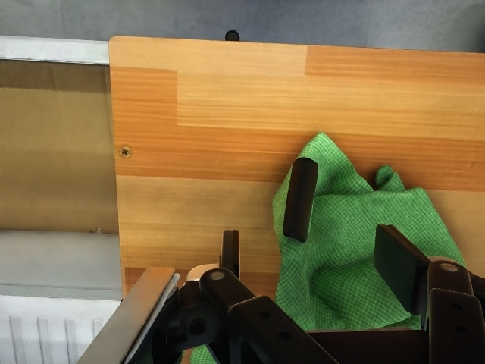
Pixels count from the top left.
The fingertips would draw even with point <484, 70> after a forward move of 4 cm.
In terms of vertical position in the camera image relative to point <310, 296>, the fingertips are further up.
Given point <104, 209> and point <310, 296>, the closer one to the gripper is point <310, 296>.
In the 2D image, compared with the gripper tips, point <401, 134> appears higher.
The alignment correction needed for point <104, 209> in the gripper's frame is 15 cm to the left and 4 cm down.
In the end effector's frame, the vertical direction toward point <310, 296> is down.
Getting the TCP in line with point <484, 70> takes 10 cm to the right and 8 cm up.
